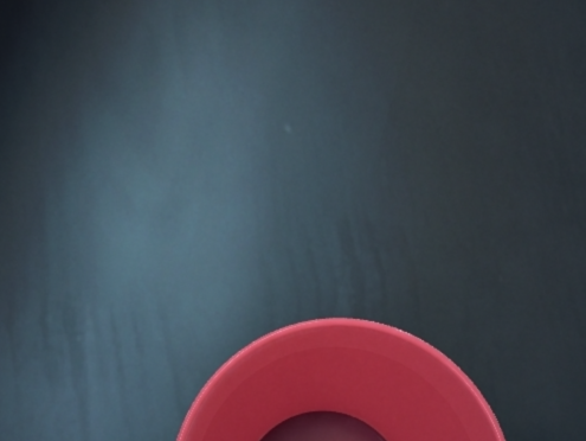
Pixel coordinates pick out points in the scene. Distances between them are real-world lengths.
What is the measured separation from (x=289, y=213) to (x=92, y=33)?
0.342ft

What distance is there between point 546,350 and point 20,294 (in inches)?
7.04

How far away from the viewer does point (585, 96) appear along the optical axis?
30.7cm

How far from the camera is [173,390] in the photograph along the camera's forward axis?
0.876 feet

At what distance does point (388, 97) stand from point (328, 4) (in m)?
0.046

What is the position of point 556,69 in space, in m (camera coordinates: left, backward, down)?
(-0.100, -0.311, -0.057)

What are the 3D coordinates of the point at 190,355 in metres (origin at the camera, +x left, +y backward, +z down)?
(0.034, -0.271, 0.045)

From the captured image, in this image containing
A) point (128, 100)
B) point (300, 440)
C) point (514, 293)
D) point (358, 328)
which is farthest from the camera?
point (128, 100)

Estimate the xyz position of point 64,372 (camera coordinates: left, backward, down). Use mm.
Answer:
(75, -268, 50)

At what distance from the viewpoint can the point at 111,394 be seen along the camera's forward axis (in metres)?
0.266

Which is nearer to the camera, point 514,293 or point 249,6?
point 514,293

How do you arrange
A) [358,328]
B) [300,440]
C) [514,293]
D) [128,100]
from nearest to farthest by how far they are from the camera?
1. [358,328]
2. [300,440]
3. [514,293]
4. [128,100]

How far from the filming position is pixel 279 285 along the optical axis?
0.918 feet

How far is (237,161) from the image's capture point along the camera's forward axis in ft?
0.969

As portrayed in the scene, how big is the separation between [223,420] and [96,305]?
88mm

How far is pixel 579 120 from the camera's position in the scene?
0.995ft

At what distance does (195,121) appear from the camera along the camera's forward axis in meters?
0.301

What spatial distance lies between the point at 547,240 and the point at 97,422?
165 mm

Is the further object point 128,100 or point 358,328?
point 128,100

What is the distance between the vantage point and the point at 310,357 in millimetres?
210

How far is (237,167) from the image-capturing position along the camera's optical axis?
295 mm

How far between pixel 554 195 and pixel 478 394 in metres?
0.130
